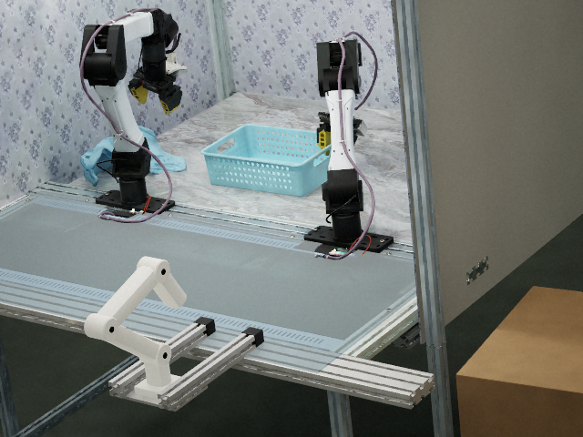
Q1. What depth would a depth sensor at the camera report for the light blue plastic basket located at (x=243, y=155)?
(A) 6.8 ft
(B) 14.7 ft
(C) 3.2 ft
(D) 1.5 ft
A1. (B) 14.7 ft

Q2. Which is more close to camera, the spot at (x=107, y=360) or the spot at (x=212, y=163)?
(A) the spot at (x=212, y=163)
(B) the spot at (x=107, y=360)
A2. (A) the spot at (x=212, y=163)

Q3. How far is the spot at (x=15, y=311) from me, looking through this camera?
(A) 12.7 ft
(B) 6.5 ft
A3. (A) 12.7 ft

Q4. Say the depth of the spot at (x=404, y=106).
(A) 11.3 ft
(B) 16.8 ft
A4. (A) 11.3 ft

Q5. The spot at (x=15, y=311) and the light blue plastic basket located at (x=243, y=155): distance?
(A) 2.8 ft
(B) 6.1 ft
(C) 0.6 ft
(D) 1.3 ft
A5. (A) 2.8 ft

